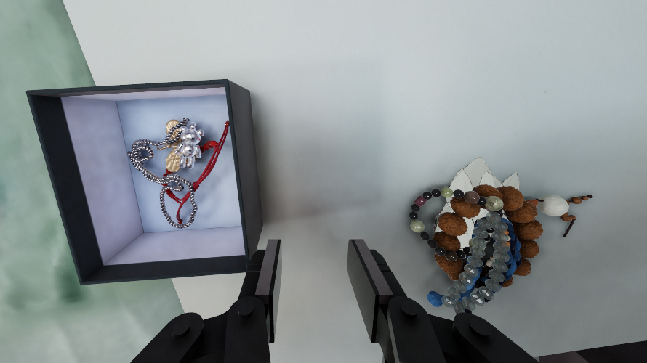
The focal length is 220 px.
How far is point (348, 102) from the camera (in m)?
0.17
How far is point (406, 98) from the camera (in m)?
0.17
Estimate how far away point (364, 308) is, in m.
0.09
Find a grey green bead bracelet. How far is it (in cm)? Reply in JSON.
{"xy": [486, 292], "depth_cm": 16.3}
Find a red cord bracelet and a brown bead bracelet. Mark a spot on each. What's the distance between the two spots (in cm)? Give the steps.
Red cord bracelet: at (206, 170), depth: about 15.1 cm
Brown bead bracelet: at (512, 195), depth: about 16.9 cm
Difference across the image: about 23.3 cm
Depth difference = 16.9 - 15.1 = 1.8 cm
Distance = sqrt(difference across the image^2 + depth difference^2) = sqrt(23.3^2 + 1.8^2) = 23.4 cm
